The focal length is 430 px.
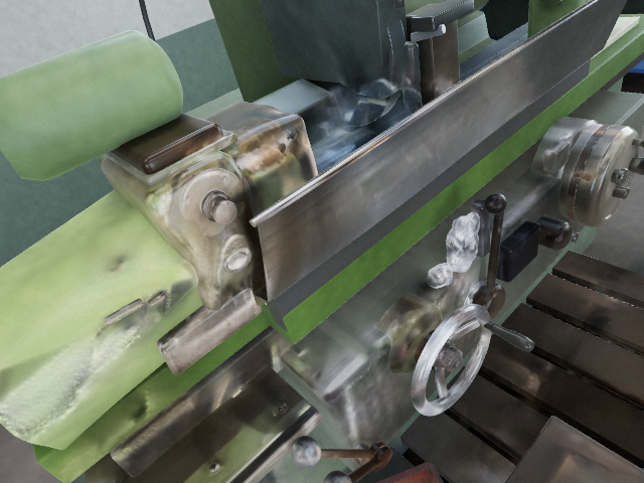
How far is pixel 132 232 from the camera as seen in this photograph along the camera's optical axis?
0.551 m

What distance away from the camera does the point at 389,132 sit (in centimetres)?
54.8

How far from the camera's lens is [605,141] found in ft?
2.982

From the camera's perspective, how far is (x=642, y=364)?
4.252ft

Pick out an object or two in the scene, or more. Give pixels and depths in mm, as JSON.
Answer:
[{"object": "crumpled silvery wrapping", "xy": [461, 240], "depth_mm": 758}, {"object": "control lever", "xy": [491, 291], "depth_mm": 833}, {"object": "short ball lever", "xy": [337, 478], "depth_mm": 600}, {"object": "dark knob", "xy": [555, 234], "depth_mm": 911}, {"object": "handwheel", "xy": [439, 358], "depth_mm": 720}, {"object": "machinery", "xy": [194, 230], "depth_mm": 524}]

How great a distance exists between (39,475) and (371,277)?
66.43 inches

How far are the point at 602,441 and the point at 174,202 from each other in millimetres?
1303

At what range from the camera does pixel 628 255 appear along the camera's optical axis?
181.1 cm

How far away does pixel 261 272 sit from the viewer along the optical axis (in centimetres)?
62.3

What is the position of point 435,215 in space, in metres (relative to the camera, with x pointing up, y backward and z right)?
(0.049, -0.814, 0.214)

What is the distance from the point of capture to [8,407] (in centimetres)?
46.0

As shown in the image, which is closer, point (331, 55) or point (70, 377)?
point (70, 377)

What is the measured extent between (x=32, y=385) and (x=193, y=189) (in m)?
0.278

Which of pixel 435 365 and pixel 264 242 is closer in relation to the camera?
pixel 264 242

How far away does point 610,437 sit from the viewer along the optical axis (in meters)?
1.162

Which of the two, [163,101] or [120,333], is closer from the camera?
[120,333]

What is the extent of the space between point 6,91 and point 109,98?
9.8 cm

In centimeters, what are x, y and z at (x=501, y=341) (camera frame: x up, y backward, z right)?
(-34.3, -147.2, 61.5)
